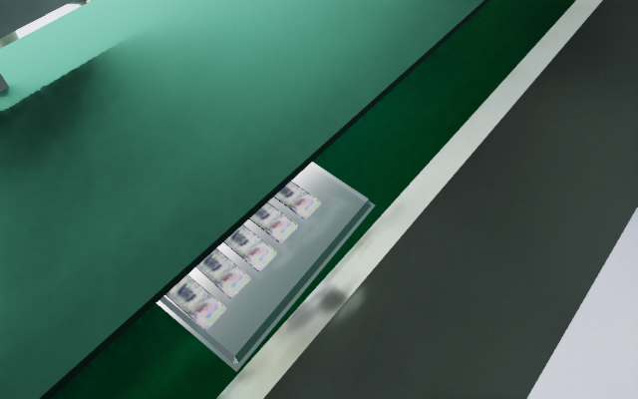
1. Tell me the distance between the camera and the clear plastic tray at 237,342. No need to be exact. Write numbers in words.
Ninety-six centimetres
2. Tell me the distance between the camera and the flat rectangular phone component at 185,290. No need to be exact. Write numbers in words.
One hundred centimetres
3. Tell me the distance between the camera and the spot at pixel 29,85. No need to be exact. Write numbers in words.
Sixty-six centimetres
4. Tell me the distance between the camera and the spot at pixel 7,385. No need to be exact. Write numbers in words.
Forty-six centimetres
